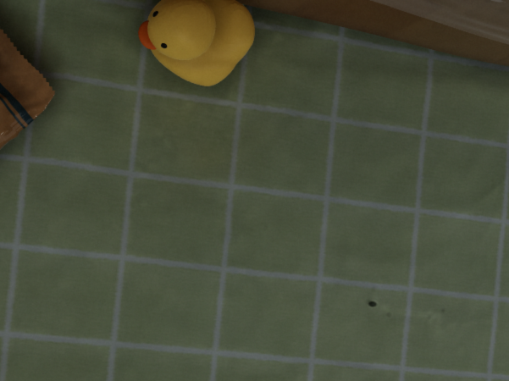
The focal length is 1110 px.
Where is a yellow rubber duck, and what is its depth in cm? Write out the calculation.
Pixel: (202, 30)
Endpoints: (159, 2), (238, 61)
Size in the image = √((238 - 159)² + (61 - 2)²) = 99 px
True size ≈ 4.6 cm
Depth = focal length × true size / size in the image = 1110 × 4.6 / 99 = 51.6 cm
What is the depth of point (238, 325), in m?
0.53
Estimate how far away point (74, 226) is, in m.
0.51
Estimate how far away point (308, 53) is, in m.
0.54
